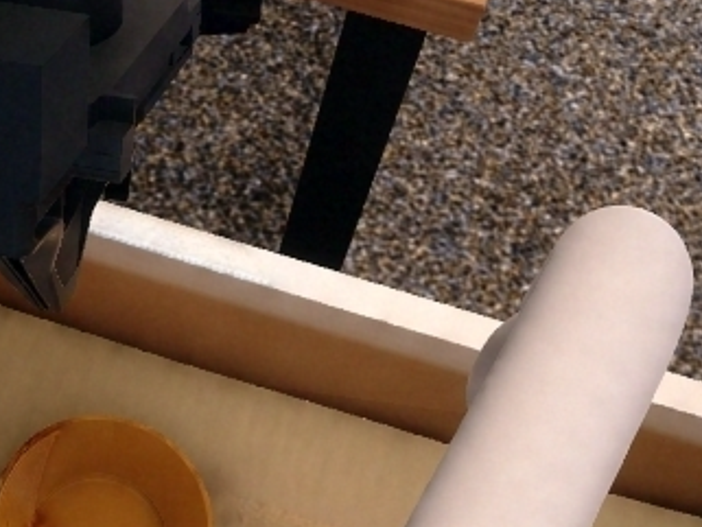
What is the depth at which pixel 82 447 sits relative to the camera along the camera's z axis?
578 millimetres

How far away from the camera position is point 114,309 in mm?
593

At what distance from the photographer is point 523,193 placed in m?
1.205

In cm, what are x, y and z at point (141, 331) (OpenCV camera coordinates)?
(-7.9, 2.6, 60.4)

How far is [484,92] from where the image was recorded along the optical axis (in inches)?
48.87

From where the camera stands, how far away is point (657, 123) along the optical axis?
4.118ft

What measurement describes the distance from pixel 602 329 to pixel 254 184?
914 millimetres

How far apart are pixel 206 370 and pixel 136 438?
0.053 m

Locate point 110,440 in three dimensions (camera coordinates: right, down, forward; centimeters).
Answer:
(-8.7, 6.4, 57.8)

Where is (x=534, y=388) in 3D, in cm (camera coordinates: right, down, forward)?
(2.9, 2.0, 25.9)

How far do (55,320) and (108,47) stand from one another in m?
0.283

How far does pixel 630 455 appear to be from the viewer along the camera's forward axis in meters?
0.595

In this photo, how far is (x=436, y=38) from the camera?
1.258 metres

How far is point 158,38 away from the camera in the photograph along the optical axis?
14.11 inches

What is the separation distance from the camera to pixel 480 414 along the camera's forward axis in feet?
0.856
